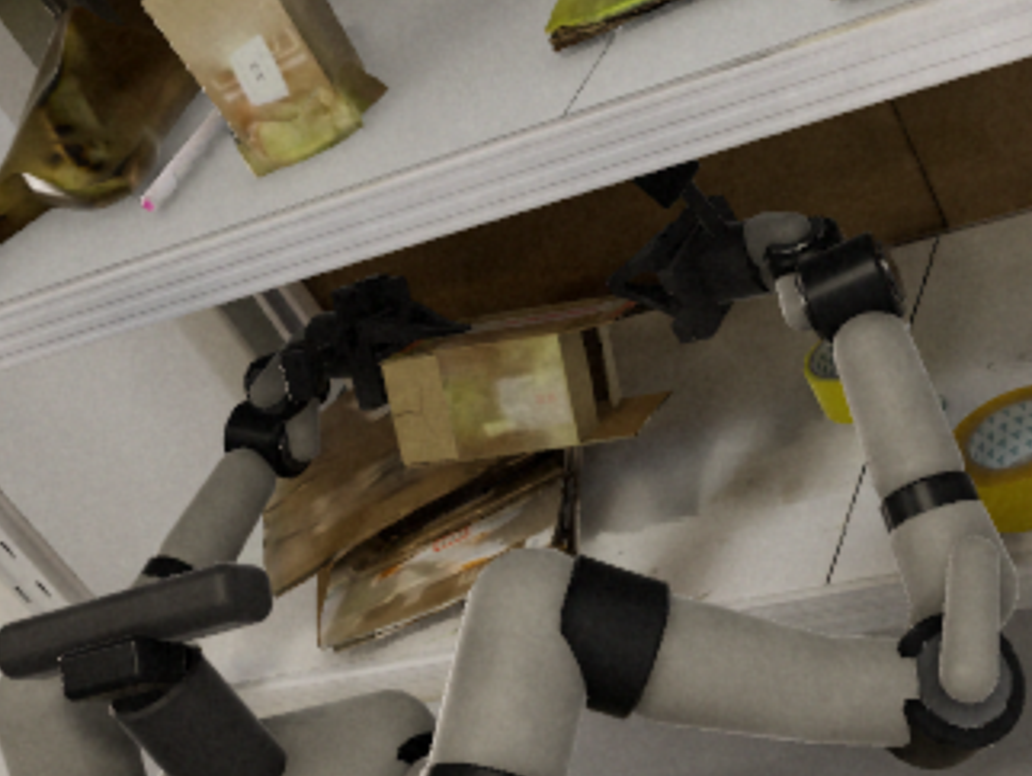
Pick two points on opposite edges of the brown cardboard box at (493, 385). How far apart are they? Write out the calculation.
Actual size ≈ 18.6 cm
Edge pixels: (388, 402), (614, 367)
Size in pixels = √((614 - 388)² + (402 - 367)²) = 229 px
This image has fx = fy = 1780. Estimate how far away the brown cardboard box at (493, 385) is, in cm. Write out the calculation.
Depth = focal length · actual size / size in pixels = 1780 · 18.6 / 229 = 144.6 cm
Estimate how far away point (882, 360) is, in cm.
116.8
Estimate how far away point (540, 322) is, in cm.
141.5
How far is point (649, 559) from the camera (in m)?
1.507
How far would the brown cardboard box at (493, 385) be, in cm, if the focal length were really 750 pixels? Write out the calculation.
Depth = focal length · actual size / size in pixels = 750 · 18.6 / 229 = 60.9 cm
